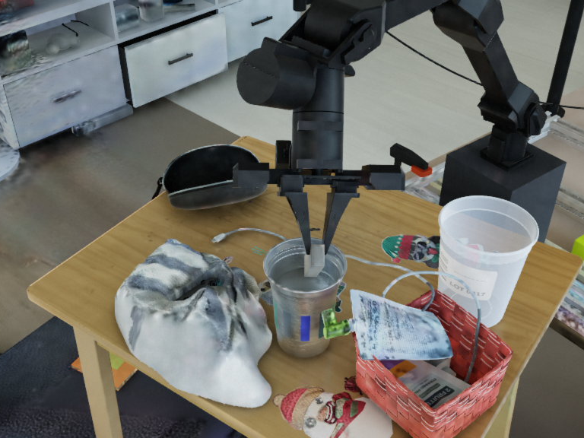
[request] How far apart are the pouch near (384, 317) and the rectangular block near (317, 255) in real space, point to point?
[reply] 0.102 meters
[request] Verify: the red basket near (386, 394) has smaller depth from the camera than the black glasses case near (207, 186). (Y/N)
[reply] Y
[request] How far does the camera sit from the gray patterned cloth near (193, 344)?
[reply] 0.830 meters
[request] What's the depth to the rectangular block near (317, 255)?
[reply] 0.789 meters
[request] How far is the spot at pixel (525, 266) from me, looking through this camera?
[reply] 1.017 meters
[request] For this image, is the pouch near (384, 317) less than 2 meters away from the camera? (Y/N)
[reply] Y
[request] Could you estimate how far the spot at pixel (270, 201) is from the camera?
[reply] 1.138 meters
